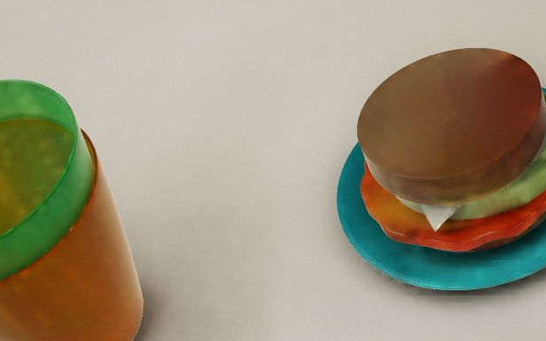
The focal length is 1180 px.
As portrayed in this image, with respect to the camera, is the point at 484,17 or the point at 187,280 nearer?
the point at 187,280

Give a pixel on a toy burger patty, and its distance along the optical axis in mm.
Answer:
(412, 125), 414 mm

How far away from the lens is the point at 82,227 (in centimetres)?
38.0

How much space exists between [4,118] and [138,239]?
0.275ft

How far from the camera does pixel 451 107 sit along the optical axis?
16.33 inches

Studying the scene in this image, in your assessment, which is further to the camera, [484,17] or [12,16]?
[12,16]

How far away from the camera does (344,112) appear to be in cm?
49.0

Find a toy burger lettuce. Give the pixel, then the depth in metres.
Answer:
(517,197), 0.401 metres

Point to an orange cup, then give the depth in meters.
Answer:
(44,324), 0.395 meters

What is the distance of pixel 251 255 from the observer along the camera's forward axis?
0.454 m

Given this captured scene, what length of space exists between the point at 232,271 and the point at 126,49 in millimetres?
152

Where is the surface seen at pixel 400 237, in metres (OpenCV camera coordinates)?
(0.045, 0.024, 0.416)

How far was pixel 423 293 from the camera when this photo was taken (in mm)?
421

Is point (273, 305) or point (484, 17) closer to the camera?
point (273, 305)

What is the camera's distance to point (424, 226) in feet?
1.356

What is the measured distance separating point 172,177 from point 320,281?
3.57 inches

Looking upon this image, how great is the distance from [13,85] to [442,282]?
0.163m

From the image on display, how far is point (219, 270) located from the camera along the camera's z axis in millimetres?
454

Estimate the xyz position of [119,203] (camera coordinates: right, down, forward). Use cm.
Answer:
(-6.4, 1.4, 49.2)

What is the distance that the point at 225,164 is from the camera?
49.0 cm
